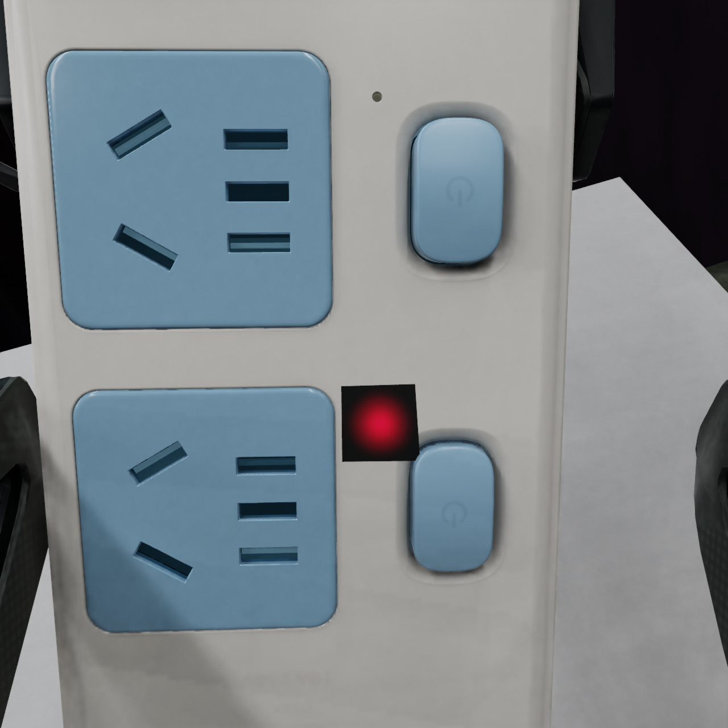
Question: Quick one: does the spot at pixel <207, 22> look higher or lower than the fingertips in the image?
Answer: In the image, the spot at pixel <207, 22> appears higher than the fingertips.

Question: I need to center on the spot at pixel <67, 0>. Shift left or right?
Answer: Pretty sure it's left.

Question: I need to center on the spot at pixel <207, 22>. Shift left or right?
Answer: Pretty sure it's left.

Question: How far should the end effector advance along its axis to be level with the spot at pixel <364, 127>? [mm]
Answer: About 16 mm.

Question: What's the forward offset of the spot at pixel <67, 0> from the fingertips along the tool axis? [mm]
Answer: About 23 mm.

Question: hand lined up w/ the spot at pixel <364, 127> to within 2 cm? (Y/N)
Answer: N

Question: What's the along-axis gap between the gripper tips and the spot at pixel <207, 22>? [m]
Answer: 0.02 m forward.

